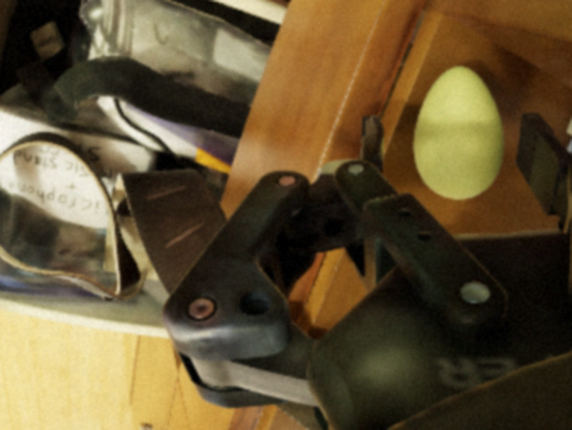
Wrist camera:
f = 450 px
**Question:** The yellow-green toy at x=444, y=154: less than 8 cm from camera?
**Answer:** no

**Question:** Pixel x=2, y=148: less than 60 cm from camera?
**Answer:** yes

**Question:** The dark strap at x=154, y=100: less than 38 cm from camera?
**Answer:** yes

